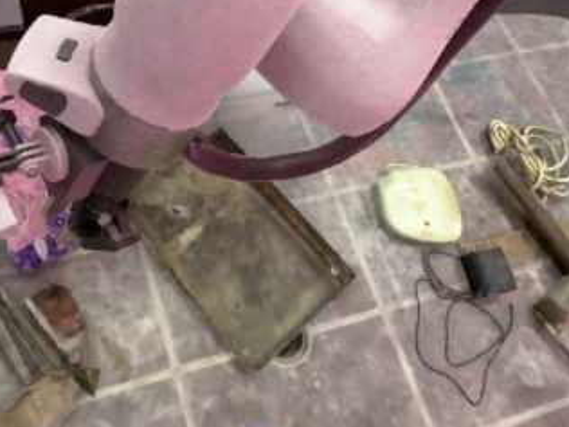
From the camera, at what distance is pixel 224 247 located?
60.2 cm

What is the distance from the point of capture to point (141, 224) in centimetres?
57.8

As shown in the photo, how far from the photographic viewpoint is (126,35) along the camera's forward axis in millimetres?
284

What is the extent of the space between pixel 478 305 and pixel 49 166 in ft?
1.665

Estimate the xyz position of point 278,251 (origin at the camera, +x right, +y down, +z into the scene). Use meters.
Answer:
(-0.011, 0.041, 0.622)

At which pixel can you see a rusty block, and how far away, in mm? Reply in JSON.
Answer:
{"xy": [72, 345], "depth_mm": 496}

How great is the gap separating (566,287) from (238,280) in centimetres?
35.9

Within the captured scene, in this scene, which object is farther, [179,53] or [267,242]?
[267,242]

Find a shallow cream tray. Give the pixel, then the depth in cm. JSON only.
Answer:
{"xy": [422, 215], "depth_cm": 70.1}

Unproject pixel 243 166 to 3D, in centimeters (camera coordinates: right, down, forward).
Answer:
(-3.7, -4.1, 48.6)

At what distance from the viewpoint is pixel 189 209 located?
1.976 feet

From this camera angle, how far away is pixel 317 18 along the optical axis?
0.335m

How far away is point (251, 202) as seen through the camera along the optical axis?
0.631 m

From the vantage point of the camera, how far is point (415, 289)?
664 mm

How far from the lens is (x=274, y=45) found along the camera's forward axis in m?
0.348

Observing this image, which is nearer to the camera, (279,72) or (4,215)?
(4,215)

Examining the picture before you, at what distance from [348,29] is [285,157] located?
18.6cm

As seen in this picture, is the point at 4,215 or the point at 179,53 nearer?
the point at 179,53

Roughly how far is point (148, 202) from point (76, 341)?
0.543 feet
